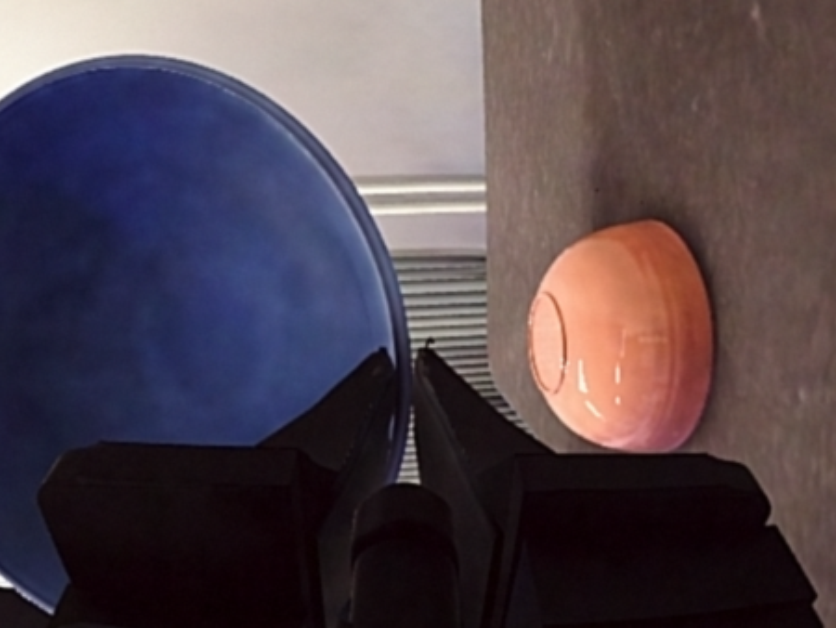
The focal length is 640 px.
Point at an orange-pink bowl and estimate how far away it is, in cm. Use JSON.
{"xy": [643, 391], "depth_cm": 32.4}
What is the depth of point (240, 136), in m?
0.162
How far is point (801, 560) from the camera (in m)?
0.241
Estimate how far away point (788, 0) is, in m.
0.221
